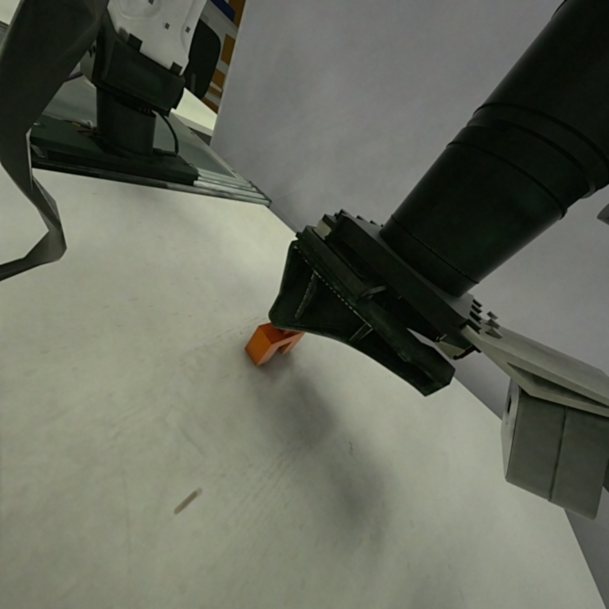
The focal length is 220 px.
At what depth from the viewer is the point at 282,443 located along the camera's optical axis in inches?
6.54

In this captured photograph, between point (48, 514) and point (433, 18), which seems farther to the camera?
point (433, 18)

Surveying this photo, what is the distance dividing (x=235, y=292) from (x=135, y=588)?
0.693ft

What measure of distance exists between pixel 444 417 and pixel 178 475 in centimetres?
31.8

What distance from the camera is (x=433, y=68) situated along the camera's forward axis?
340 millimetres

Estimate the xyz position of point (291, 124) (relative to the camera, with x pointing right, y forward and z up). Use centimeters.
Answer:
(-2.9, 47.9, 39.4)

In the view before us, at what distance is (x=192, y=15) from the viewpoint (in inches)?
8.34

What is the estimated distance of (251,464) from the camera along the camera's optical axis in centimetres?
14.7

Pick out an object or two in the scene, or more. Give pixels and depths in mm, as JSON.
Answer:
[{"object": "orange fork-shaped bracket", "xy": [264, 338], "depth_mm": 185}]

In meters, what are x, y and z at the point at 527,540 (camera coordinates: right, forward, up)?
(0.228, 0.223, -0.241)

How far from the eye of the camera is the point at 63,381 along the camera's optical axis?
0.127m

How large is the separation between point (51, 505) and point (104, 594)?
43 millimetres

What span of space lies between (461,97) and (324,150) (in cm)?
23.2

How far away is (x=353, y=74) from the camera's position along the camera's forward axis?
0.397m

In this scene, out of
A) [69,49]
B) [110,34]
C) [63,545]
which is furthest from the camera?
[110,34]

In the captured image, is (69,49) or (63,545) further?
(63,545)

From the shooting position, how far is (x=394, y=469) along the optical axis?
0.659 feet

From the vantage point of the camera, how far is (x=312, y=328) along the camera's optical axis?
0.145 metres
